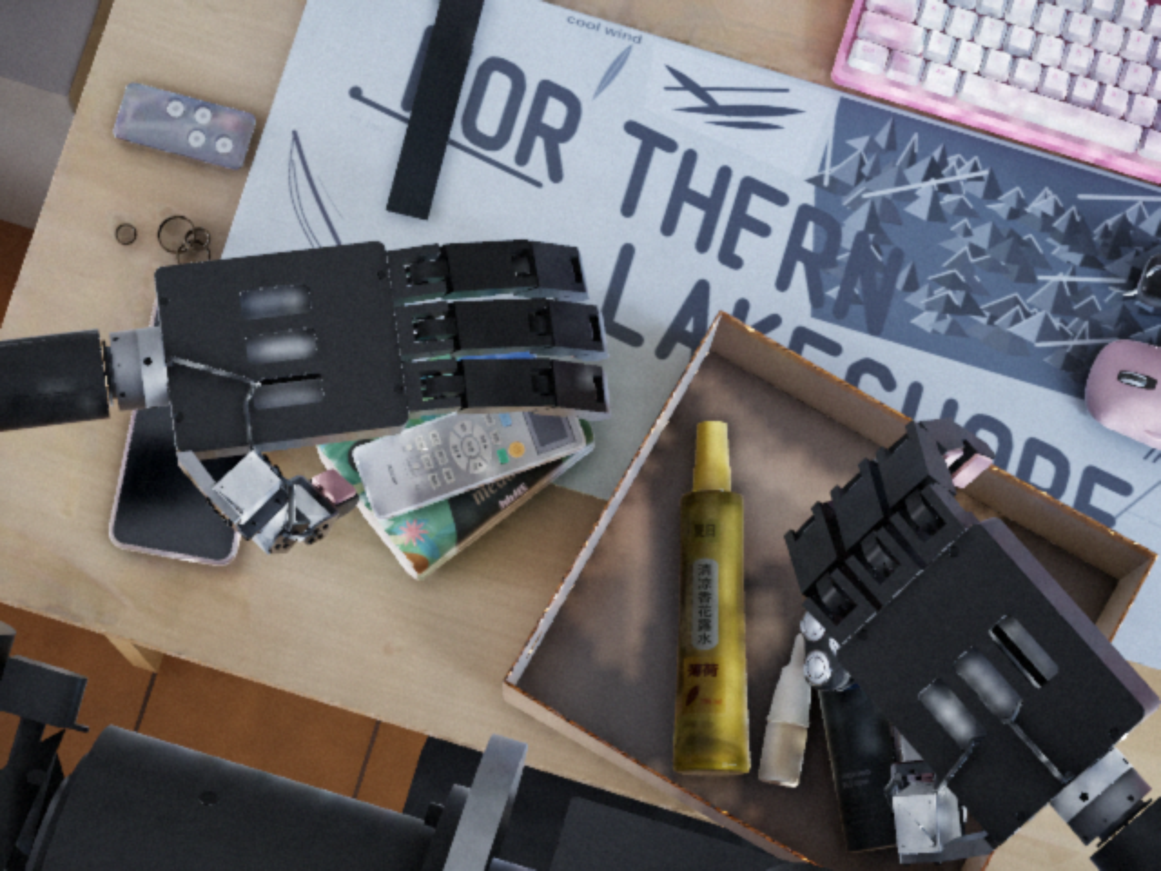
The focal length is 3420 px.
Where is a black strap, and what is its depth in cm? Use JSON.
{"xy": [448, 33], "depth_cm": 216.5}
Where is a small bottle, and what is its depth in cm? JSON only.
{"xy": [779, 755], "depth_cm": 206.4}
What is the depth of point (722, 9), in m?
2.18
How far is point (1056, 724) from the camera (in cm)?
174.2
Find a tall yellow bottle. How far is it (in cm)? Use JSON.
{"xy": [719, 528], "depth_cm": 207.1}
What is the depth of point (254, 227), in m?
2.14
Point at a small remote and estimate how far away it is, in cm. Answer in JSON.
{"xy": [149, 118], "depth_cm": 215.2}
